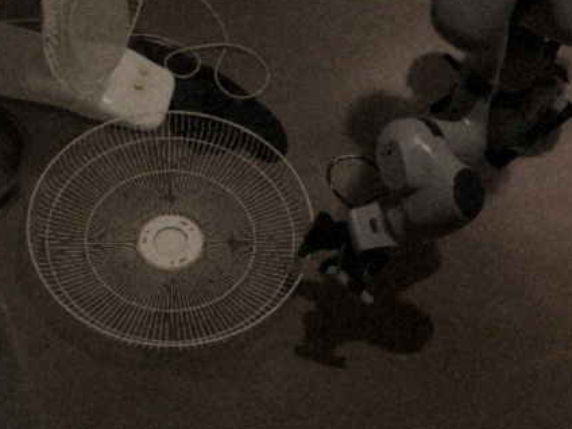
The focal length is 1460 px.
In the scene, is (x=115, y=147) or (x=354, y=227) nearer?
(x=354, y=227)

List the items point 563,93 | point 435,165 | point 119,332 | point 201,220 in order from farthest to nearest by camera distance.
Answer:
point 563,93, point 201,220, point 119,332, point 435,165

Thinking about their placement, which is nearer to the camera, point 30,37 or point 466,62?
point 466,62

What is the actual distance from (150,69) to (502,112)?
0.619m

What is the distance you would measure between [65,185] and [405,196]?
0.632m

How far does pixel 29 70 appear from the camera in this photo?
250.1cm

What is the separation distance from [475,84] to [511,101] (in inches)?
14.41

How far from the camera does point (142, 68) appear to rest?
2.551 meters

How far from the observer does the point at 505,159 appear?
253.3 centimetres

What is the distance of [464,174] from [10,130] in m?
0.828

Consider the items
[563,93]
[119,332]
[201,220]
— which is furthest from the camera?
[563,93]

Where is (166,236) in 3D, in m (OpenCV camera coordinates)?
(-0.197, 0.037, 2.404)

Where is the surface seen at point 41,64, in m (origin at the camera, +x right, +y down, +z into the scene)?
(-0.422, -0.259, 2.509)

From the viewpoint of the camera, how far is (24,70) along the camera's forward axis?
2500 millimetres

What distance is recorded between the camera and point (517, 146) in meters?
2.549

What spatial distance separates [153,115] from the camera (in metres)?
2.525

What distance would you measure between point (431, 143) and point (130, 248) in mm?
576

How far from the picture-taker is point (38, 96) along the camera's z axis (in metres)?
2.512

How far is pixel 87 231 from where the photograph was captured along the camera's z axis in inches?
93.89

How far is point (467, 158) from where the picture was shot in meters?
2.138

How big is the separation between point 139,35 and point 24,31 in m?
0.213

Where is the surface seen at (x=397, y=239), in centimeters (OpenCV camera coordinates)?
(16.2, 3.6, 212.5)

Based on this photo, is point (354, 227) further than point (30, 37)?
No
